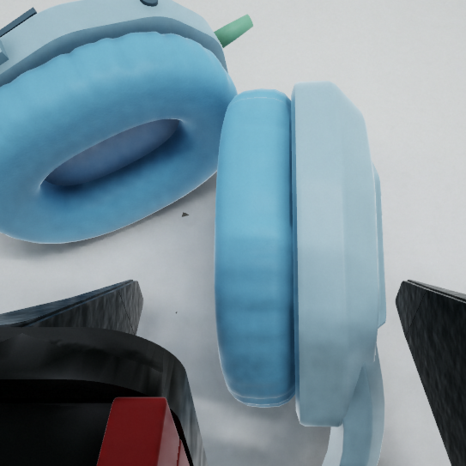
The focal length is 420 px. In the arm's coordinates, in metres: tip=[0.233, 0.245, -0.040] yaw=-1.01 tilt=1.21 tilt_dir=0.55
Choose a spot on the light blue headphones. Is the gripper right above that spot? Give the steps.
Light blue headphones: at (53, 118)
Spot straight below the gripper: (264, 296)
Error right in the picture ≈ -0.062 m
Error up in the picture ≈ 0.033 m
Picture right, in the arm's axes = (cos(yaw), sin(yaw)) = (cos(-1.01), sin(-1.01)) = (0.532, -0.847)
Picture up, in the arm's axes = (-sin(yaw), cos(yaw)) = (0.847, 0.532)
Move = error right × picture right + error up × picture up = -0.062 × (0.532, -0.847) + 0.033 × (0.847, 0.532) = (-0.005, 0.070) m
New position = tip + move = (0.233, 0.245) + (-0.005, 0.070) = (0.228, 0.315) m
Distance to move = √((-0.005)² + 0.070²) = 0.070 m
Lined up (within 0.02 m)? 0.070 ≥ 0.02, so no
